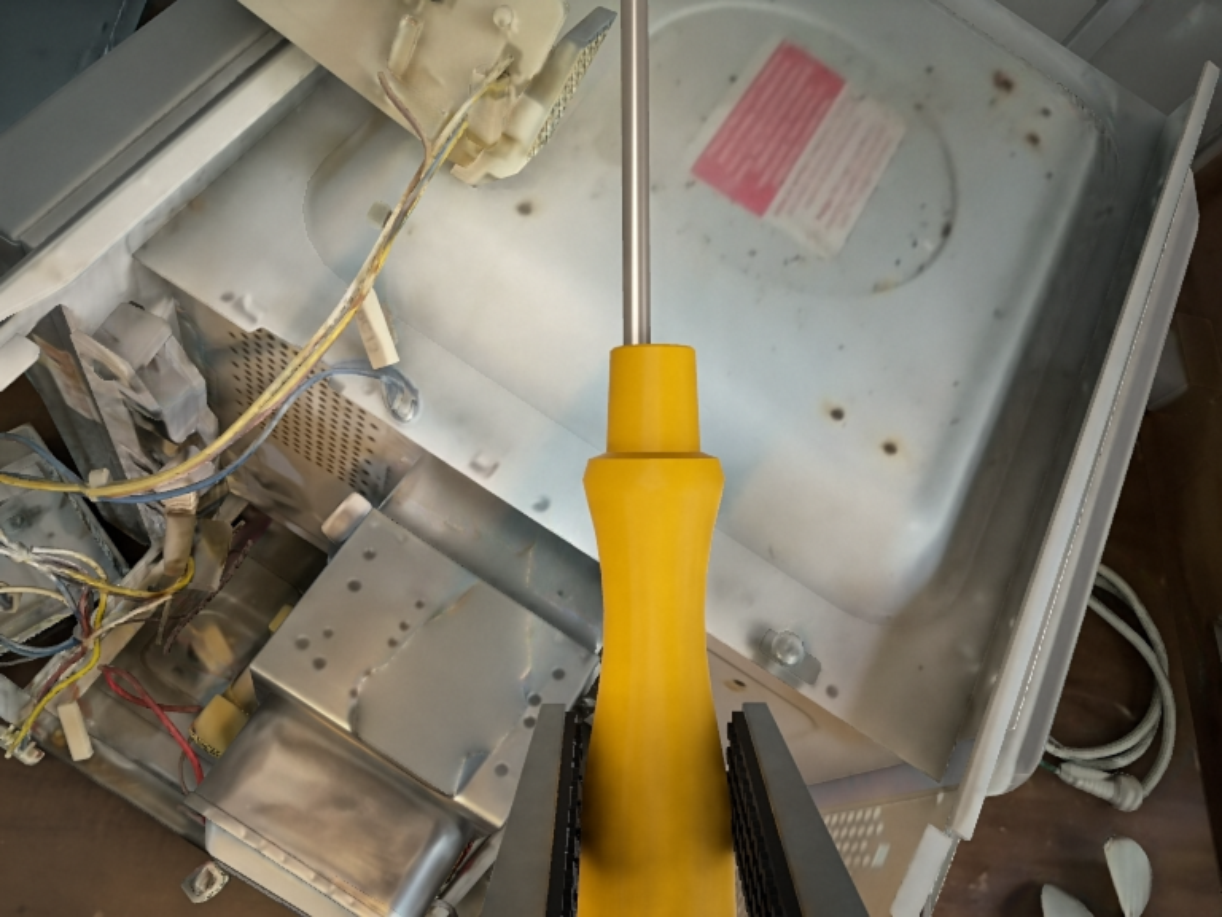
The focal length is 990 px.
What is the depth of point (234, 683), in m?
0.430
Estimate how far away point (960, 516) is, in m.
0.346
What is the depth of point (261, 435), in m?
0.300
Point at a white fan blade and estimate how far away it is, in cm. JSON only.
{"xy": [1130, 893], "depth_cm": 59.0}
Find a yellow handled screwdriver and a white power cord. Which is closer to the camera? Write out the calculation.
Yellow handled screwdriver: pixel (626, 858), depth ~ 16.3 cm
White power cord: pixel (1081, 774), depth ~ 62.1 cm
Compare the depths: 16.3 < 62.1
Closer to the camera: yellow handled screwdriver
